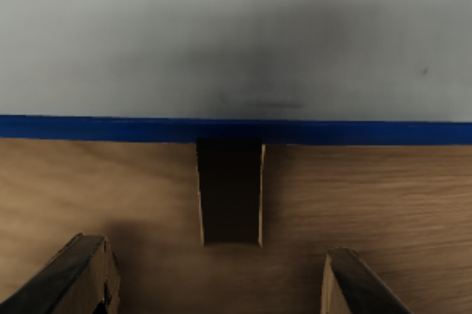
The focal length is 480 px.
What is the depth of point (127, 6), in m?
0.08
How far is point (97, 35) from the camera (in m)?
0.08
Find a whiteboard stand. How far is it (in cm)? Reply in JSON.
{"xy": [236, 207], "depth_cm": 9.2}
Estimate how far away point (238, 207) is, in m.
0.09
